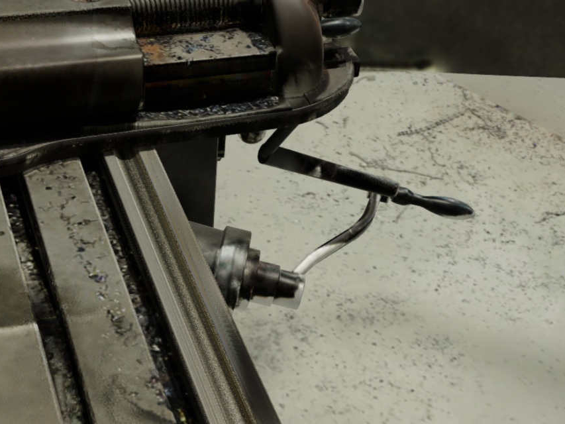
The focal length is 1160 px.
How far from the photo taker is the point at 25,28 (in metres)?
0.865

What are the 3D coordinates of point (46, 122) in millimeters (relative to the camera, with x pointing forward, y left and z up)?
(893, 180, 69)

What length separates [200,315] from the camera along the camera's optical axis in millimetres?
760

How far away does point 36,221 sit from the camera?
2.687ft

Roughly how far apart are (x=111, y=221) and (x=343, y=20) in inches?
21.85

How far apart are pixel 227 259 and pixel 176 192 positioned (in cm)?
11.4

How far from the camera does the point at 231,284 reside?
1185 millimetres

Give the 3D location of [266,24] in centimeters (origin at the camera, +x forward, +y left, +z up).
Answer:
(94.6, 1.3, 15.2)

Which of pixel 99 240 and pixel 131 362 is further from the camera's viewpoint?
pixel 99 240

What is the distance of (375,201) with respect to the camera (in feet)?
4.288

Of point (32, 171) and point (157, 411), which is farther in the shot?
point (32, 171)

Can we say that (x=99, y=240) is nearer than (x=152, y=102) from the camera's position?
Yes

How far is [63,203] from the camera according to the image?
2.747ft

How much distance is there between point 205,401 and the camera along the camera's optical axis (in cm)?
69.3

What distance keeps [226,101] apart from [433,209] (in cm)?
46.7

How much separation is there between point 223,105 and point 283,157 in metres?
0.152

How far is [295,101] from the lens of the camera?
947mm
